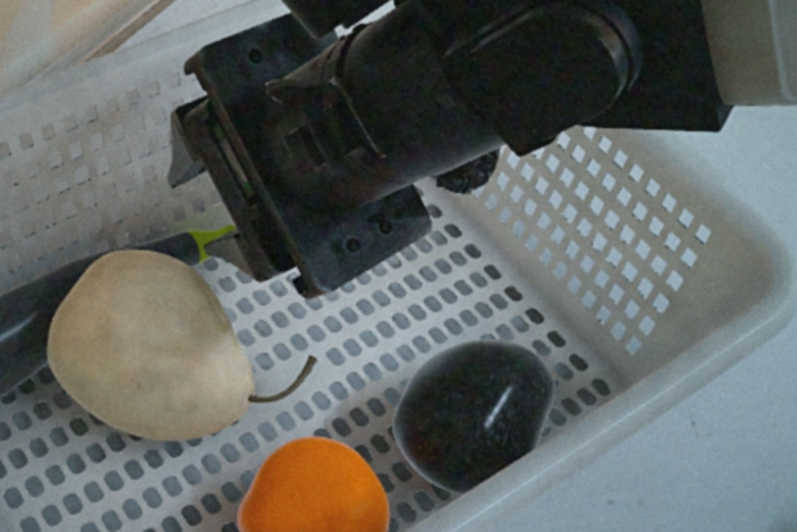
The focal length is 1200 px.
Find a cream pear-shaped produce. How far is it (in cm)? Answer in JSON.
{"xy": [119, 325], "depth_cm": 47.5}
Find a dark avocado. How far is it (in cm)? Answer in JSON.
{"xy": [497, 415], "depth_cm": 47.6}
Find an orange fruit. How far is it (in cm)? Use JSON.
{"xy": [304, 520], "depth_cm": 45.4}
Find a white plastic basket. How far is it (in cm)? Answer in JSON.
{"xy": [750, 306], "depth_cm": 46.8}
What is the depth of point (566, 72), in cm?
31.2
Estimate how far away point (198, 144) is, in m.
0.46
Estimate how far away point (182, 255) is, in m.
0.56
